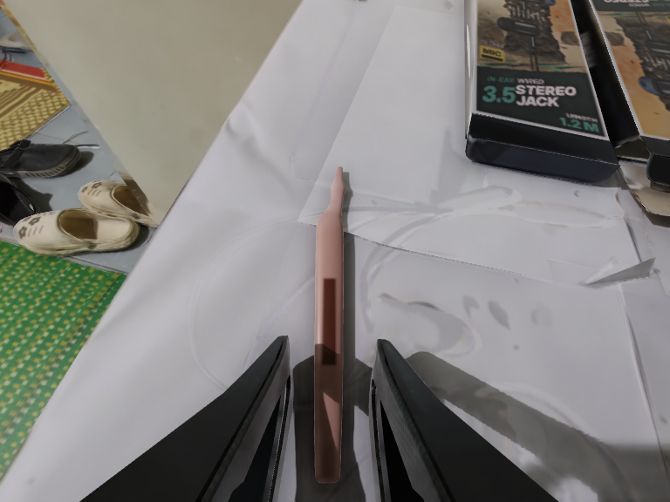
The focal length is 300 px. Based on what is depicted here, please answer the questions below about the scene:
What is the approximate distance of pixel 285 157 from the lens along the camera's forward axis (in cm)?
15.6

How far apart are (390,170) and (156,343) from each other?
0.13 m

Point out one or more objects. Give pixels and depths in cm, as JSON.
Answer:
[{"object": "black clog", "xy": [41, 161], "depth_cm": 100.0}, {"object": "cream clogs", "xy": [33, 235], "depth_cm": 82.2}, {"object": "earphone box", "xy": [510, 71], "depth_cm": 16.9}]

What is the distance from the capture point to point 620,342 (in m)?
0.11

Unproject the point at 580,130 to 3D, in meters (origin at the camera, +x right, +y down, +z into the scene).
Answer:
(0.124, -0.061, 0.150)

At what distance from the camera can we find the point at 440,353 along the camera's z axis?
0.362 ft

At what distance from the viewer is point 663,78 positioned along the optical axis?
0.17m

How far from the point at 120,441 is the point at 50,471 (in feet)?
0.07

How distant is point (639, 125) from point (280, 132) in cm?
18.6

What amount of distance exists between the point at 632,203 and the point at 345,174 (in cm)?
14.4

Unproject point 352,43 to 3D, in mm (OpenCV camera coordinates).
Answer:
(13, -147, 211)

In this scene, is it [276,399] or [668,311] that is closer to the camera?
[276,399]

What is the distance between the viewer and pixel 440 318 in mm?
117

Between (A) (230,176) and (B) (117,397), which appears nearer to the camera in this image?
(B) (117,397)

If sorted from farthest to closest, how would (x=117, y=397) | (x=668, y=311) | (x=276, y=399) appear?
1. (x=668, y=311)
2. (x=117, y=397)
3. (x=276, y=399)

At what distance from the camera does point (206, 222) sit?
0.443 feet

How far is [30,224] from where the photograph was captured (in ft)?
2.73

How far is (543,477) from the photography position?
93mm
